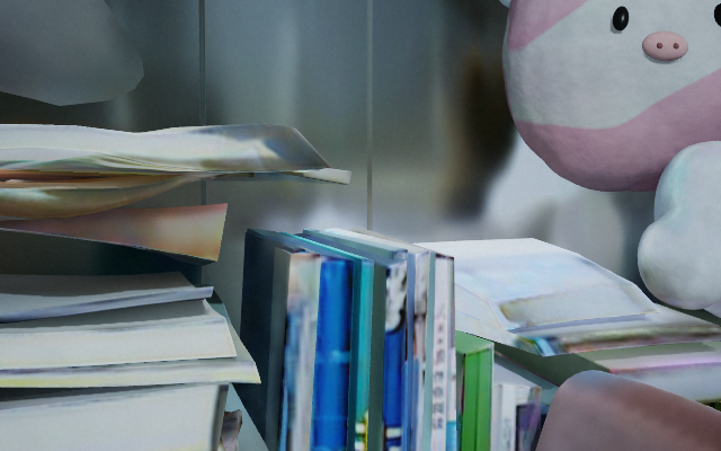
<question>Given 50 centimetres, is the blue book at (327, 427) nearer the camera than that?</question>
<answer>yes</answer>
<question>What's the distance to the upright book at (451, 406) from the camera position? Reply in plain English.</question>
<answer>Around 29.2 centimetres.</answer>
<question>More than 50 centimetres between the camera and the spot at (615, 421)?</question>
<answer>no</answer>
